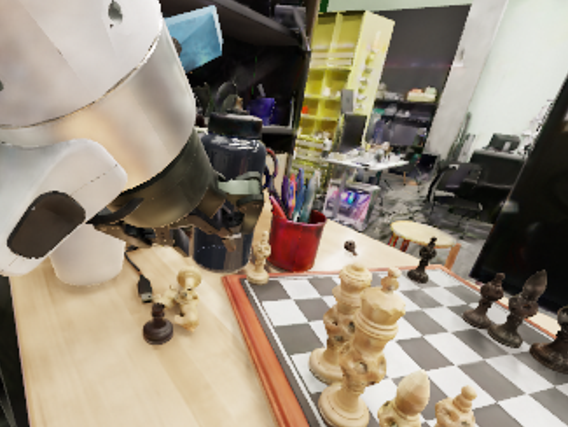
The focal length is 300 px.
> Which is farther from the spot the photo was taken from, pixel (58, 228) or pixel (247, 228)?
pixel (247, 228)
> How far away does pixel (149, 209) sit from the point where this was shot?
163 mm
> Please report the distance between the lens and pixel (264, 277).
367 mm
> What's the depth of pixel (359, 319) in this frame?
194 mm
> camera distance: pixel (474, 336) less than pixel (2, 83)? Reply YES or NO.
NO
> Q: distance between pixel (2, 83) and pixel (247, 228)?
189 mm
